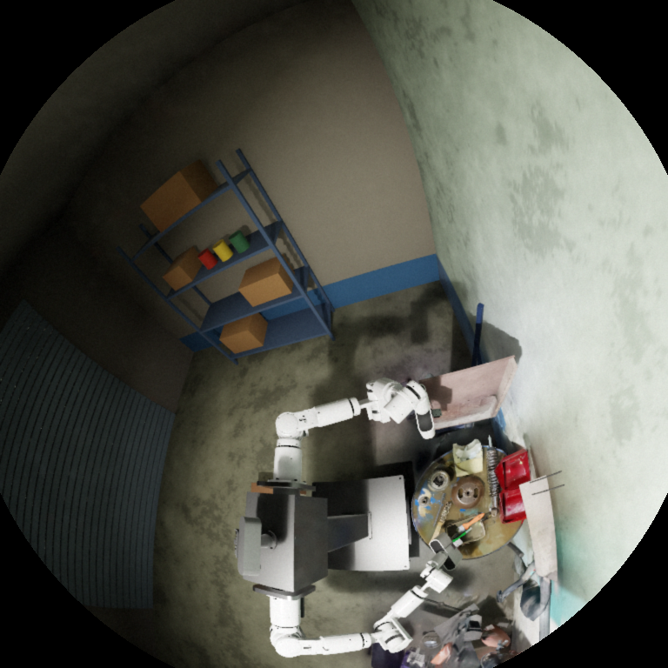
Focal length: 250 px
Tell me the distance between the red plastic housing located at x=511, y=472 and pixel x=450, y=497. (Unit: m) Answer in a sentence.
Answer: The straight-line distance between the red plastic housing located at x=511, y=472 and pixel x=450, y=497 is 0.306 m.
Depth to the brown drum located at x=470, y=481, please. (Unit: m) Answer in a sentence.
Answer: As far as I can tell, the brown drum located at x=470, y=481 is 0.911 m from the camera.
Please identify which of pixel x=424, y=424 and pixel x=450, y=497 is nearest the camera. Answer in a sentence.
Answer: Looking at pixel x=424, y=424 and pixel x=450, y=497, the camera sits closer to pixel x=424, y=424.
Is the camera more than 0.4 m away from pixel x=439, y=540? Write 1 for yes and 0 for no.
Answer: 1
Which one is more in the foreground, the coil shock absorber located at x=491, y=463 or pixel x=330, y=533? Answer in a sentence.
Answer: Between the coil shock absorber located at x=491, y=463 and pixel x=330, y=533, the lens is nearest to pixel x=330, y=533.
distance from pixel x=376, y=410 to pixel x=439, y=540 (m)? Answer in a sentence.
Answer: The 3D distance between pixel x=376, y=410 and pixel x=439, y=540 comes to 0.608 m.
Compare the depth of pixel x=269, y=589 and pixel x=433, y=568. Which is farther? Answer in a sentence.
Answer: Between pixel x=269, y=589 and pixel x=433, y=568, the object deeper in the scene is pixel x=433, y=568.
What's the z-distance of the red plastic housing located at x=511, y=472 from the camera (m)? Answer in a sentence.
Answer: From the lens, the red plastic housing located at x=511, y=472 is about 0.822 m away.
